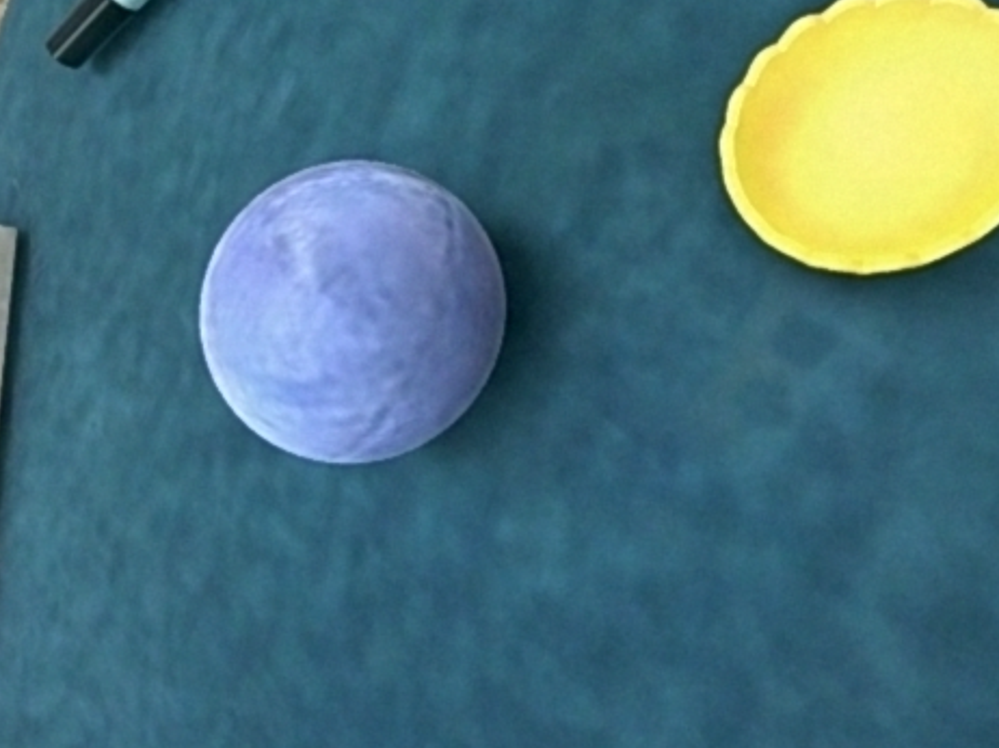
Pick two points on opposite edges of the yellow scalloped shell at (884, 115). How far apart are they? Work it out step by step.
Real size ≈ 4.6 cm
Edge pixels: (832, 5), (950, 252)
Size in the image = sqrt((950 - 832)^2 + (252 - 5)^2) = 274 px
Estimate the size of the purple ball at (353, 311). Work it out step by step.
Real size ≈ 5.6 cm
Edge pixels: (201, 311), (505, 311)
Size in the image = 505 - 201 = 304 px
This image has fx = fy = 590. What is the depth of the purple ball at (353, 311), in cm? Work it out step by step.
Depth = focal length * real size / size in the image = 590 * 5.6 / 304 = 10.9 cm
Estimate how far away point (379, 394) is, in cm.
10.4
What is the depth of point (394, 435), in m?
0.112
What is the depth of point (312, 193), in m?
0.106
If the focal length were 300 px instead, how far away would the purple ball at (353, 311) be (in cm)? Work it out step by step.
Depth = focal length * real size / size in the image = 300 * 5.6 / 304 = 5.5 cm
